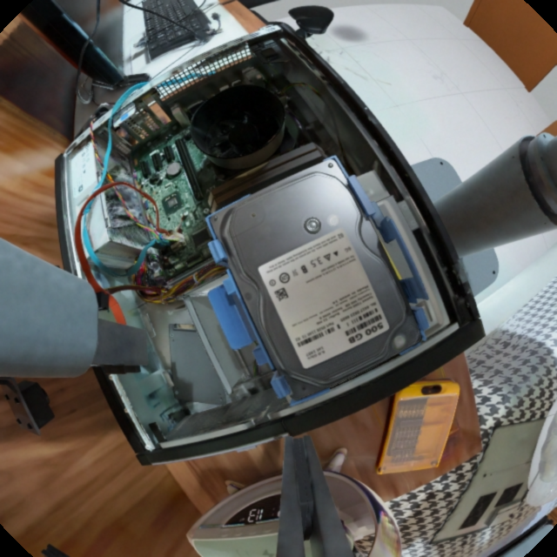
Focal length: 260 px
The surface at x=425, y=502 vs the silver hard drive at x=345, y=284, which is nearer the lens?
The silver hard drive at x=345, y=284.

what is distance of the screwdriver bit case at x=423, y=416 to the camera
I'd estimate 24.2 cm.

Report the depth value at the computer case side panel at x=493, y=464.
Roughly 33.4 cm.

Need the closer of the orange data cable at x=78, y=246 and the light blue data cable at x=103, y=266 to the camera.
Closer: the orange data cable

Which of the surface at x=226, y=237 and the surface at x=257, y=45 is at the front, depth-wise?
The surface at x=226, y=237 sits closer.

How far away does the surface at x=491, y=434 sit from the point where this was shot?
Its depth is about 33.9 cm.

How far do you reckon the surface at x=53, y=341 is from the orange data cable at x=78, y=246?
My estimate is 11.4 cm.

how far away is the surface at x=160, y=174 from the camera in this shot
Estimated at 30.9 cm.

